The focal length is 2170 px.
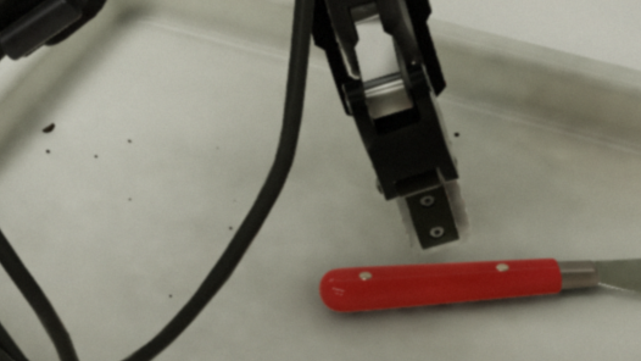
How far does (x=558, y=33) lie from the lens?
3.040ft

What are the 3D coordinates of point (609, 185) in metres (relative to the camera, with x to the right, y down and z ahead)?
(0.111, 0.002, 0.835)

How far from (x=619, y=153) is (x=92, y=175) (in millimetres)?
206

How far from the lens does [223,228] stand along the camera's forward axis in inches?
31.97

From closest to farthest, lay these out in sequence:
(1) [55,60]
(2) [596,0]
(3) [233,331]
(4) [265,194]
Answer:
(4) [265,194] → (3) [233,331] → (1) [55,60] → (2) [596,0]

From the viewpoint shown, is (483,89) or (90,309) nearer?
(90,309)

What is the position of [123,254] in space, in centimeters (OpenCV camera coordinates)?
(-7.3, 2.7, 79.9)

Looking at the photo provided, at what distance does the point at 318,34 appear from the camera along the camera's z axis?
68.4 centimetres

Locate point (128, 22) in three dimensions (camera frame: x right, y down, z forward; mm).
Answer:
(-81, -67, 917)

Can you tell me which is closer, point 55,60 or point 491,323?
point 491,323

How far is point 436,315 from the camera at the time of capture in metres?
0.775

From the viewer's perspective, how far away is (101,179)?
834 mm

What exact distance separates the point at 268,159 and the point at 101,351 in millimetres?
125

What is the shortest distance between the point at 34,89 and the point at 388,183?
0.227 metres

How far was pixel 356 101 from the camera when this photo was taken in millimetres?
646

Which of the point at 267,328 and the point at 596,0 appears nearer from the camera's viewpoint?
the point at 267,328

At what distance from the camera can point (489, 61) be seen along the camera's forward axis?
865 mm

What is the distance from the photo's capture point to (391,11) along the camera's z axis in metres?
0.656

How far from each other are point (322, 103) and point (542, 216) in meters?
0.110

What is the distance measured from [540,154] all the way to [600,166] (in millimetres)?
24

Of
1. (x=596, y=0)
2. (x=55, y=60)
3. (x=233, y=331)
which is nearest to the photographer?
(x=233, y=331)

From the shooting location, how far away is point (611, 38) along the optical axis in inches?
36.38

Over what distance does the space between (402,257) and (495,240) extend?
36 millimetres
